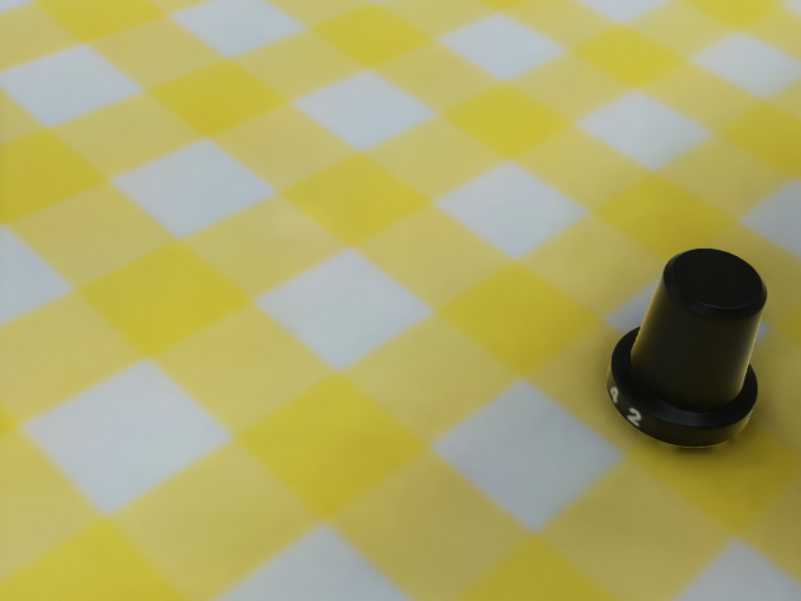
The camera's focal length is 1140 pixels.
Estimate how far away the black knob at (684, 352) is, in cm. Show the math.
Actual size ≈ 4.0 cm
Edges: (676, 446), (695, 248)
Apparent size = sqrt((695 - 676)^2 + (446 - 248)^2) = 199 px
Distance from the camera = focal length * actual size / apparent size = 1140 * 4.0 / 199 = 22.9 cm
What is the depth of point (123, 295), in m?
0.25
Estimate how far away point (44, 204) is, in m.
0.27
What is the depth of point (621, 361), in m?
0.24
